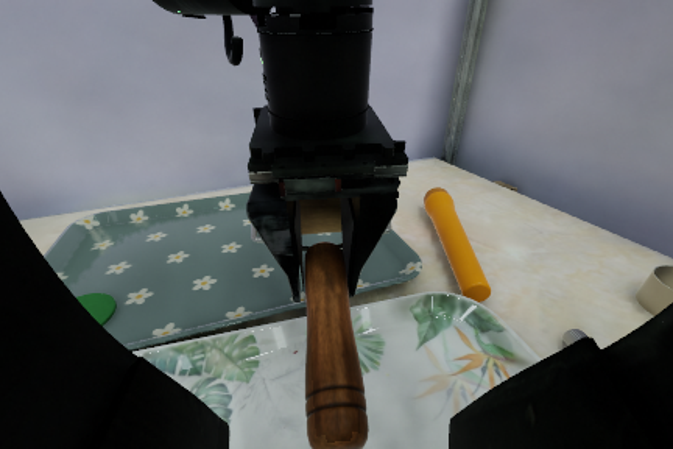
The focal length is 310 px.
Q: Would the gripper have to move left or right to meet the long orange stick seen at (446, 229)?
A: Right.
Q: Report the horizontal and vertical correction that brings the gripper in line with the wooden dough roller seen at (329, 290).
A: Left 0.6 centimeters, then up 1.3 centimeters.
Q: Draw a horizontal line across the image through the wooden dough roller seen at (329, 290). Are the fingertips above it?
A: No.
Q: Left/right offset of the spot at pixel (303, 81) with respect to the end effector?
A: Left 1.8 centimeters.
